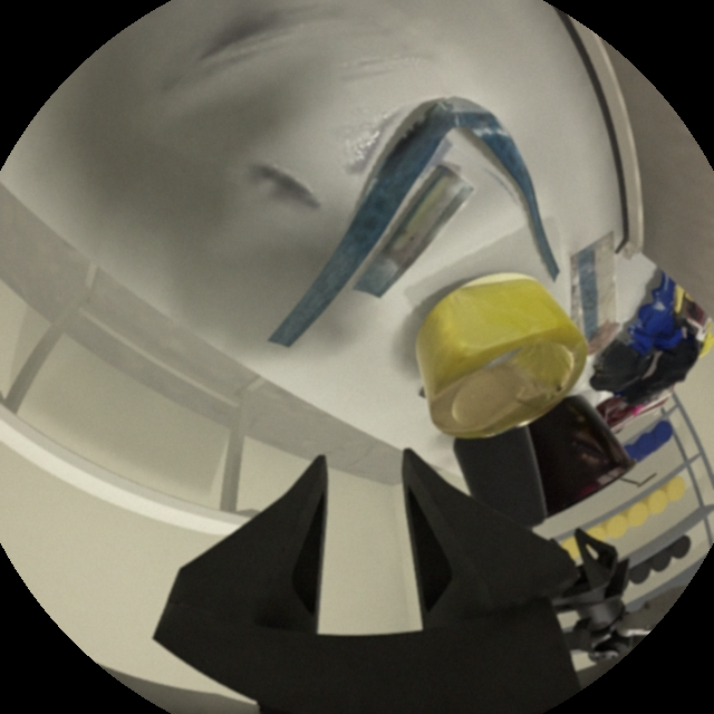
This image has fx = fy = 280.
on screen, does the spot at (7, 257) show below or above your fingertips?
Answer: above
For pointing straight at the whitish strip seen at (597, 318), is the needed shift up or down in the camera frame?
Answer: up
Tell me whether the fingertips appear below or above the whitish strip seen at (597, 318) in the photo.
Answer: below
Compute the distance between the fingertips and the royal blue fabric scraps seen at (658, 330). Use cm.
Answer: approx. 27.5 centimetres
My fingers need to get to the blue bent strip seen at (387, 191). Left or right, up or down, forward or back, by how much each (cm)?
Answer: 1.0 centimetres right / 10.5 centimetres up / 3.3 centimetres forward
